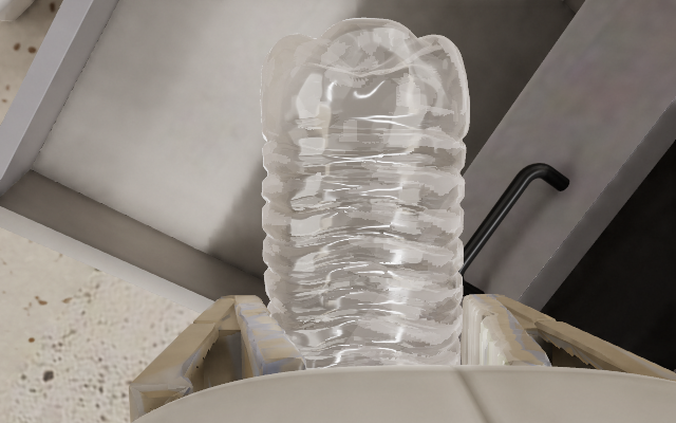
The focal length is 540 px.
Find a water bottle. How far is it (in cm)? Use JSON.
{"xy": [334, 188], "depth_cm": 13.7}
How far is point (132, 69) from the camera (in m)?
0.56
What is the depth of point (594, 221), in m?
0.30
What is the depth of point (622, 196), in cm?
30.0
